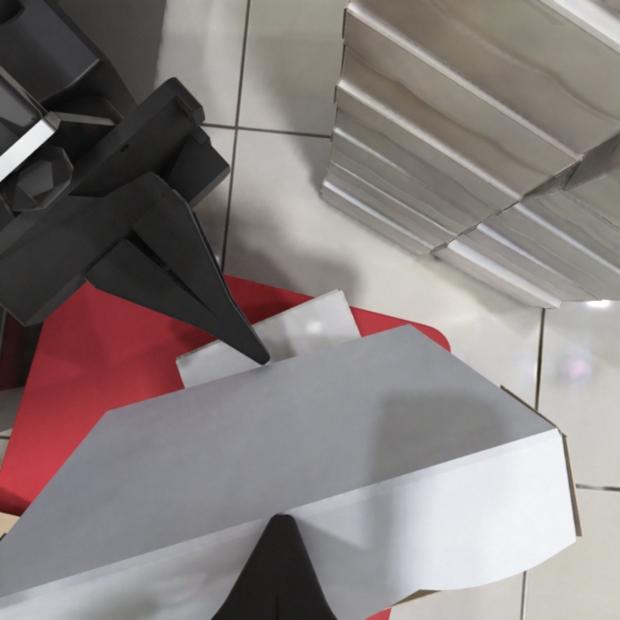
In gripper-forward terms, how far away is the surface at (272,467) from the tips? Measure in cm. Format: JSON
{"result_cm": 1.9}

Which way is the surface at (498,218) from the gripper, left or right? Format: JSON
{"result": "right"}

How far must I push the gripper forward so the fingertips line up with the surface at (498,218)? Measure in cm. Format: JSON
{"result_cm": 31.9}

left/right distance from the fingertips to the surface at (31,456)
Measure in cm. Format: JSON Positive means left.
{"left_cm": 19.5}

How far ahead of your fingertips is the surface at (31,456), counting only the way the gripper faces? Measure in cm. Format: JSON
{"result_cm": 21.0}

